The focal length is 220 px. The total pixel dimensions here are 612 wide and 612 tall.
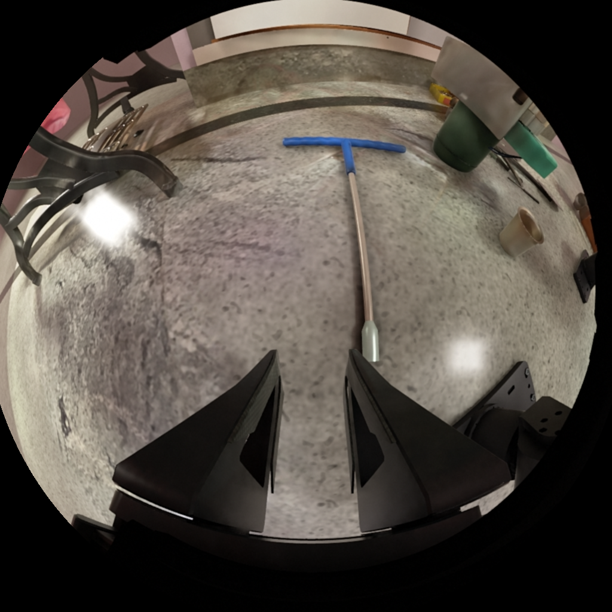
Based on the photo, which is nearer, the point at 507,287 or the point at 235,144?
the point at 507,287

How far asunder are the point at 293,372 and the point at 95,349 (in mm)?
256

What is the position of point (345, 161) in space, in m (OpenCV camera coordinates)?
(0.049, -0.181, 0.232)

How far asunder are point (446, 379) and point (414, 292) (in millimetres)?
91

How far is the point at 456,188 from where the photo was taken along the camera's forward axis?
0.24 m

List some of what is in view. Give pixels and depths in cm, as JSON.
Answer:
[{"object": "beige-brown cup", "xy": [511, 239], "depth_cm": 19.1}]

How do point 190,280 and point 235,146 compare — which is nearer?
point 190,280

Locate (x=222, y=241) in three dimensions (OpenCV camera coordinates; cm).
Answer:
(-8.8, -6.8, 21.5)

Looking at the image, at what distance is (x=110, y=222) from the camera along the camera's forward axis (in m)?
0.24

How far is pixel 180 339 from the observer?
18.9 centimetres

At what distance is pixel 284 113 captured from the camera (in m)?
0.29

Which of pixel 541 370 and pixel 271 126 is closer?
pixel 541 370

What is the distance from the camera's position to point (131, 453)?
15.5 centimetres

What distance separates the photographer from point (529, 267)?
0.670ft

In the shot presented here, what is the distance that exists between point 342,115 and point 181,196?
29.8 cm

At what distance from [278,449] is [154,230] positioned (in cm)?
28.5

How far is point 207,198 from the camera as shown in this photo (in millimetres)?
233

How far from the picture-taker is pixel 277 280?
0.20 metres
